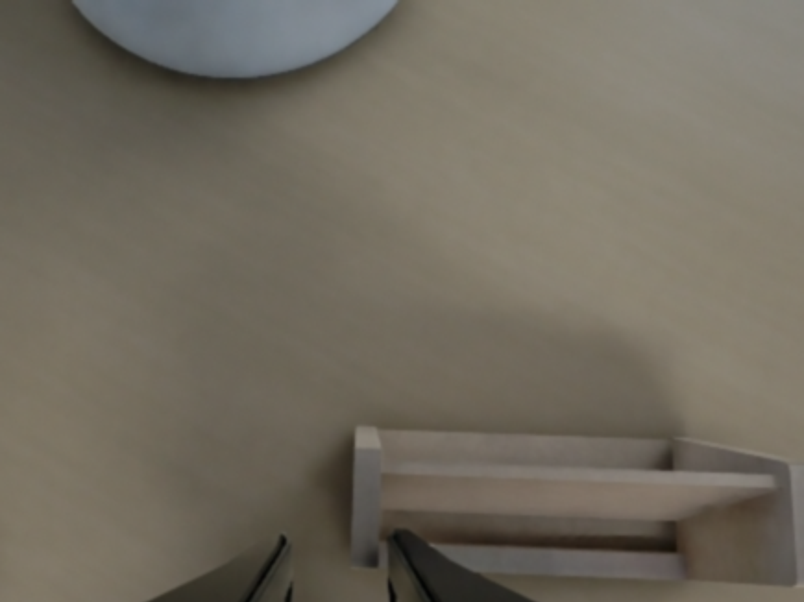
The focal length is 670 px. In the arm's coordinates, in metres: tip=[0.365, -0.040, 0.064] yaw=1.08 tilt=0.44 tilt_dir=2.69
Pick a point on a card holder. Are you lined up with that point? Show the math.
Card holder: at (426, 481)
Spot straight below the gripper: (345, 540)
Offset right in the picture ≈ 0.021 m
Offset up in the picture ≈ 0.019 m
Picture right, in the arm's axes = (cos(yaw), sin(yaw)) = (cos(1.08), sin(1.08)) = (0.471, 0.882)
Picture up, in the arm's axes = (-sin(yaw), cos(yaw)) = (-0.882, 0.471)
Move = offset right × picture right + offset up × picture up = 0.021 × (0.471, 0.882) + 0.019 × (-0.882, 0.471) = (-0.007, 0.027) m
Target = tip + move = (0.365, -0.040) + (-0.007, 0.027) = (0.358, -0.013) m
Distance to move = √((-0.007)² + 0.027²) = 0.028 m
Lined up (within 0.02 m)? 0.028 ≥ 0.02, so no
